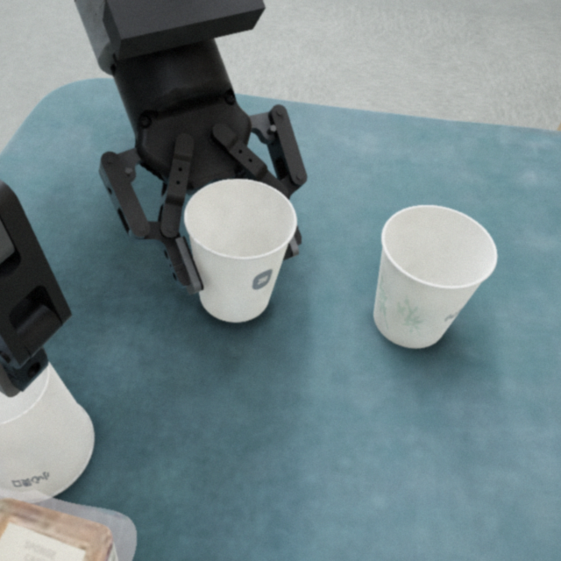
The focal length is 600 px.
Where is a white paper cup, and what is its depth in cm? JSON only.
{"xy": [234, 246], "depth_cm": 45.0}
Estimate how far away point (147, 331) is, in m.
0.435
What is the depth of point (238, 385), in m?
0.409
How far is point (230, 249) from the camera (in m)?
0.452
